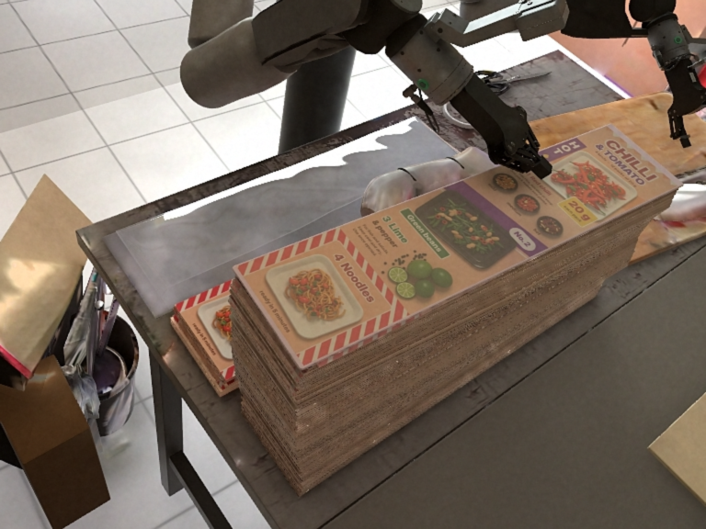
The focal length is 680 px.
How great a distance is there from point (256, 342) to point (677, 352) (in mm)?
678

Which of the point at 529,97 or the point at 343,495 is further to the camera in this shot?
the point at 529,97

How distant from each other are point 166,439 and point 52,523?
0.35 m

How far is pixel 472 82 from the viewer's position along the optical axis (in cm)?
74.8

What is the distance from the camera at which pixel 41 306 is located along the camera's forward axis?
1310 millimetres

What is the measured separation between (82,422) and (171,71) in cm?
166.2

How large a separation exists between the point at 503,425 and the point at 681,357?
0.33 meters

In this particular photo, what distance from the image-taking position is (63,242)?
4.752 ft

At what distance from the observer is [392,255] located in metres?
0.70

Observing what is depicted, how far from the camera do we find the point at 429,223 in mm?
736

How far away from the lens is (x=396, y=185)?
0.99 meters

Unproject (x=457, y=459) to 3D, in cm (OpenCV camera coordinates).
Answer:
(12.8, 24.0, 83.8)

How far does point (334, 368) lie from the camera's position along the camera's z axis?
0.64 metres

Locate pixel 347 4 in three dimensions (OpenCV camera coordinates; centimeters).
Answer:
(-0.6, -26.0, 68.0)

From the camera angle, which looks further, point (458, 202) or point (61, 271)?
point (61, 271)

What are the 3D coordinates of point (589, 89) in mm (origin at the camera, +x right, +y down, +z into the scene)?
(495, -366, 1425)

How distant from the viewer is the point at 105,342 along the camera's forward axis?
1.53 metres

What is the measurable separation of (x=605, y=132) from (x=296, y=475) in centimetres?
58.9

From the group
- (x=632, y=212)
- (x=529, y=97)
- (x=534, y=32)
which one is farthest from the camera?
(x=529, y=97)

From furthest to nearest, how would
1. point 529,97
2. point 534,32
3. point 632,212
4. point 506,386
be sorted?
point 529,97, point 506,386, point 632,212, point 534,32

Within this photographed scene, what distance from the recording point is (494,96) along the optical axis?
2.508 feet

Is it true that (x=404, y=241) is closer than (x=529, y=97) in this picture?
Yes

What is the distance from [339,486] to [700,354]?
0.59m
